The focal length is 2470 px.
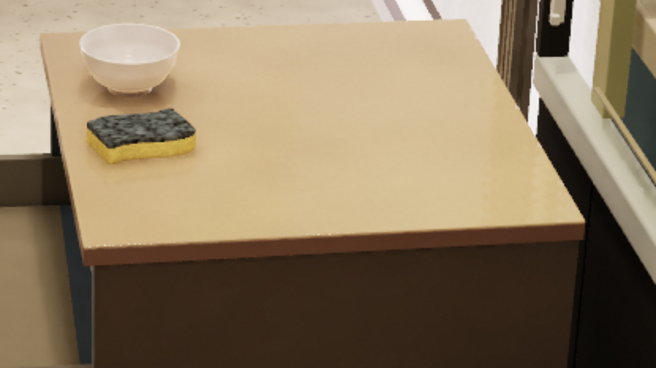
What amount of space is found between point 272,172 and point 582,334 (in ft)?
1.945

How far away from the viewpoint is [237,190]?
282.4cm

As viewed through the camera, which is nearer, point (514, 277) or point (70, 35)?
point (514, 277)

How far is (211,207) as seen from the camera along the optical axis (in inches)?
109.56

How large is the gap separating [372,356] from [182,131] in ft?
1.132

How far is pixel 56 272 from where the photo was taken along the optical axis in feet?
10.240

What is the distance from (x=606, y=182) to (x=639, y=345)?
0.211 m

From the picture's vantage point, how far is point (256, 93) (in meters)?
3.058

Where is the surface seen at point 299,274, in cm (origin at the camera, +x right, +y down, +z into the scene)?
(-3.2, 10.1, 275.8)

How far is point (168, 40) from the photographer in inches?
120.62

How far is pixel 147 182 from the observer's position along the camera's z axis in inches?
111.49

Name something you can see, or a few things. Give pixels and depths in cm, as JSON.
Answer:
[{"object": "white bowl", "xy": [139, 51], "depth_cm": 308.4}]

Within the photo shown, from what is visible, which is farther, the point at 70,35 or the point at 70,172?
the point at 70,35

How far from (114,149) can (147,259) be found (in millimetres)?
199

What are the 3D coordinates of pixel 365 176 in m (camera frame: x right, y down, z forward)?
(0.044, -0.009, 2.870)

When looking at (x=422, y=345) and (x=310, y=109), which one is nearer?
(x=422, y=345)

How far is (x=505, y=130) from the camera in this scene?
9.828 ft

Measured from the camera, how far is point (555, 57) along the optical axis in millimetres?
3355
